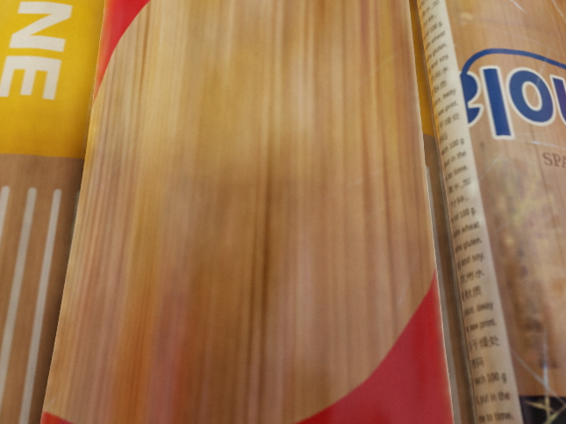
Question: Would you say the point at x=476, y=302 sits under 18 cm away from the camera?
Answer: Yes

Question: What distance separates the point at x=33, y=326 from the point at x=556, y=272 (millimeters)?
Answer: Straight-line distance, the point at x=33, y=326 to the point at x=556, y=272: 115 mm.

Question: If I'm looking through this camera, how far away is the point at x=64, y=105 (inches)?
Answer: The estimated depth of the point at x=64, y=105 from the camera is 6.1 in.

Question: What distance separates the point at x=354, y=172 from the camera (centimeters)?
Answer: Relative to the camera, the point at x=354, y=172 sits at a depth of 12.0 cm.

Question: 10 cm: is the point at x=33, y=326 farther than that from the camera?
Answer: Yes

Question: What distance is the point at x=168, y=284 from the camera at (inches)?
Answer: The point at x=168, y=284 has a depth from the camera of 4.2 in.

